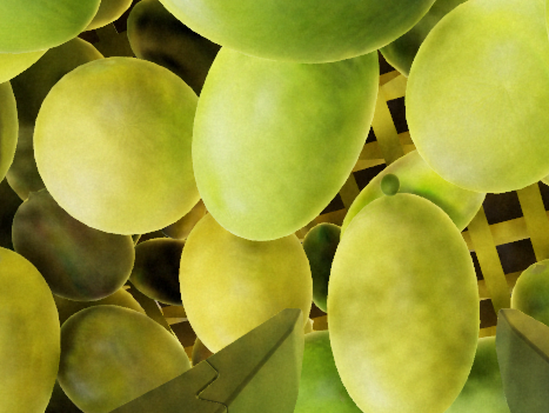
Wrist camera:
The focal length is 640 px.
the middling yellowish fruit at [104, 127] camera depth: 0.149 m
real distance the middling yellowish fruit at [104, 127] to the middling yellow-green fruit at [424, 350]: 0.085 m
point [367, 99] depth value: 0.149 m
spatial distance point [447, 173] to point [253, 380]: 0.054 m
